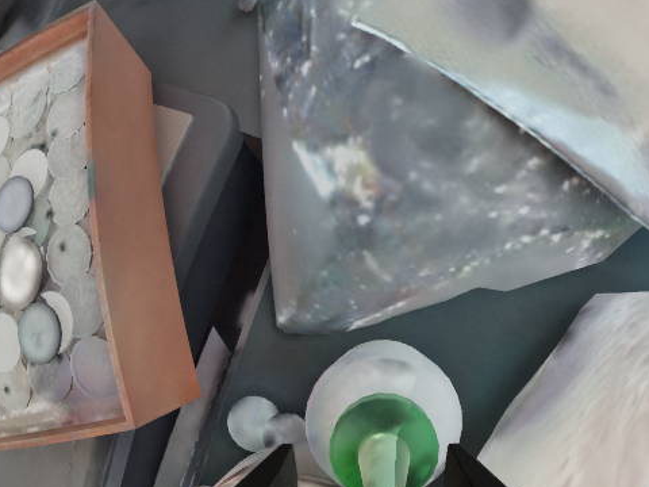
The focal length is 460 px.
Q1. Tell me whether the point at (529,210) is closer to the camera than the orange box at (141,286).
[A] Yes
[B] No
A1. B

Q2. Measure the straight-line distance from the orange box at (141,286) to the pale blue-grey disc at (37,340).
[A] 5.2 cm
[B] 3.6 cm
A2. A

Q3. Find the depth of the point at (294,436).
[A] 23.2 cm
[B] 11.1 cm
[C] 5.3 cm
A3. A

Q4. Tell me whether the pale blue-grey disc at (37,340) is closer to the camera than the point at (258,45).
[A] No
[B] Yes
A4. B

Q5. Straight-line distance, the point at (529,210) to the point at (476,466)?
[A] 10.1 cm
[B] 30.6 cm
[C] 17.6 cm
[D] 5.8 cm
A5. C

Q6. am i right that the point at (203,119) is further from camera than the point at (35,426)
[A] Yes
[B] No
A6. A

Q7. If you measured straight from the point at (203,119) to the point at (294,436) with a ruler, what would you get?
[A] 7.7 cm
[B] 11.8 cm
[C] 27.3 cm
[D] 17.9 cm
A7. D

